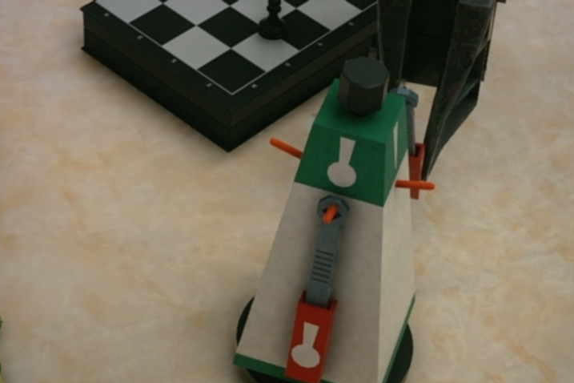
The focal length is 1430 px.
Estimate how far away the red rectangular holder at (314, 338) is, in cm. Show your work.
Actual size ≈ 2.2 cm
Edge pixels: (292, 334), (329, 341)
Apparent size = √((329 - 292)² + (341 - 334)²) = 38 px
Distance = focal length × actual size / apparent size = 1430 × 2.2 / 38 = 82.8 cm
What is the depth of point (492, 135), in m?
1.067
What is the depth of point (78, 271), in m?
0.937
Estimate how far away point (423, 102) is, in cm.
108.5
